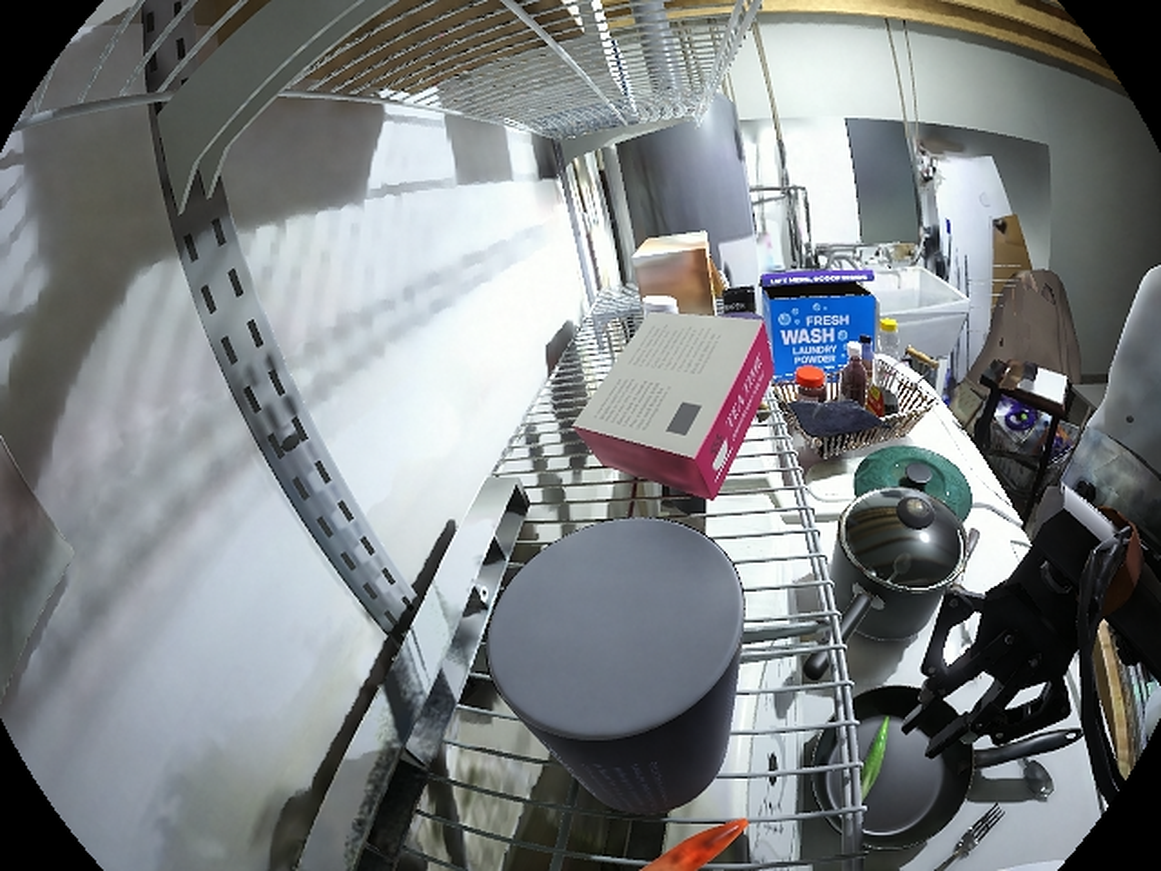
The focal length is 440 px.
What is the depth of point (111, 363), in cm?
12.2
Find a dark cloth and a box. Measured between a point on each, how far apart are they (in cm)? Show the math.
Dark cloth: pixel (815, 425), depth ≈ 73.1 cm
Box: pixel (679, 391), depth ≈ 34.9 cm
Offset across the image ≈ 34.7 cm
Depth offset = 73.1 - 34.9 = 38.2 cm
Total distance = √(offset across the image² + depth offset²) = √(34.7² + 38.2²) = 51.6 cm
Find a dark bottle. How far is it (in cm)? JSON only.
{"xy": [848, 378], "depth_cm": 79.2}
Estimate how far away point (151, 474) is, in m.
0.143
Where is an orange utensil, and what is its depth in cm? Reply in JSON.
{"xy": [693, 846], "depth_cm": 13.5}
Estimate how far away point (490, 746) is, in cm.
41.5
